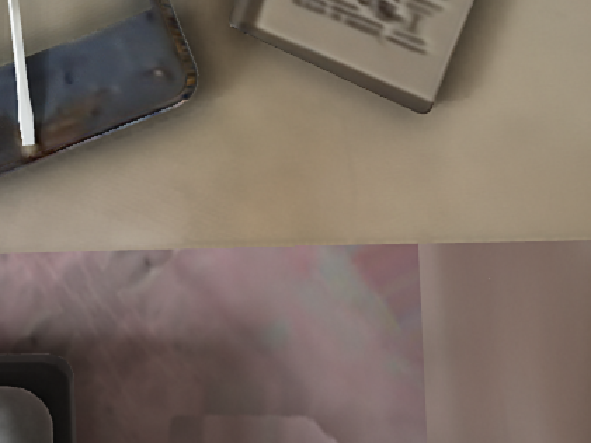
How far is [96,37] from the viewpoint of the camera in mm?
269

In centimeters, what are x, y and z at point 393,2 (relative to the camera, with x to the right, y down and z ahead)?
(2.6, -5.9, 27.5)

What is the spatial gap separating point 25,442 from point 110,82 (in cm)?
63.2

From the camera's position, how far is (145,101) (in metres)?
0.272

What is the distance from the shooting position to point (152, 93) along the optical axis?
272 millimetres

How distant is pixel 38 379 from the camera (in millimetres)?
910

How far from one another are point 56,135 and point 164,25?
42 millimetres

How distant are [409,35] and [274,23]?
3.6 centimetres

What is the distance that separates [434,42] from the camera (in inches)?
10.90

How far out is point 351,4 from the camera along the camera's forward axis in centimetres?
27.4

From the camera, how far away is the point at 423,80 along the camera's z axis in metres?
0.278

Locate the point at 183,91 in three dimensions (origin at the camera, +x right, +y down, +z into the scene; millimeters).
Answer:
(-30, -35, 272)

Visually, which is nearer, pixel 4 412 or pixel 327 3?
pixel 327 3

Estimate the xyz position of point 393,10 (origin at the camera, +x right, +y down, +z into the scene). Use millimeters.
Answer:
(26, -57, 275)

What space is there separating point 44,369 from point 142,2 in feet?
2.286

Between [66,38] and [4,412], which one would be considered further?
[4,412]

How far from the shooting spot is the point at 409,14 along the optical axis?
0.904 ft

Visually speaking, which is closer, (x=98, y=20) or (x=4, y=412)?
(x=98, y=20)

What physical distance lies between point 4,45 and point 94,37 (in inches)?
1.01

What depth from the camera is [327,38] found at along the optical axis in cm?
27.5
